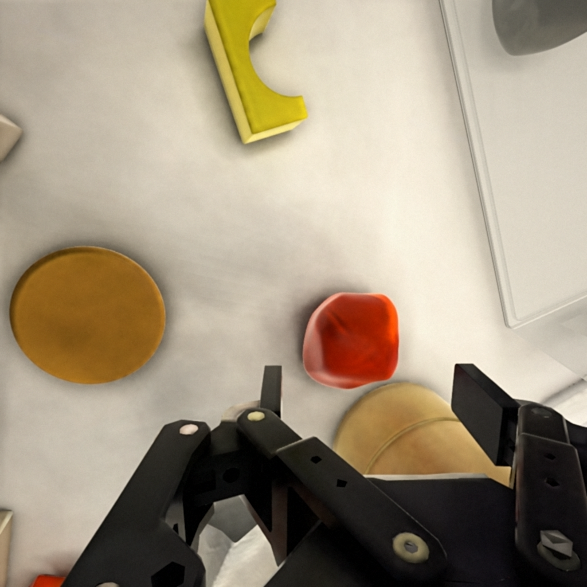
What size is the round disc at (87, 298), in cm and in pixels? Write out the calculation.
True size ≈ 7.4 cm
Opposite edges: (87, 246), (87, 383)
Size in pixels = 383 - 246 = 137 px
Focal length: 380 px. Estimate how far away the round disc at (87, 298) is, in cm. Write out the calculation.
Distance from the camera = focal length * true size / size in pixels = 380 * 7.4 / 137 = 20.5 cm
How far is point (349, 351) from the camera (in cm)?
19.1
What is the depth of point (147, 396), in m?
0.234
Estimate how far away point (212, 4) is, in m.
0.169
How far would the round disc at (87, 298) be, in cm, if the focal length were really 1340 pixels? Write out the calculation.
Distance from the camera = focal length * true size / size in pixels = 1340 * 7.4 / 137 = 72.4 cm
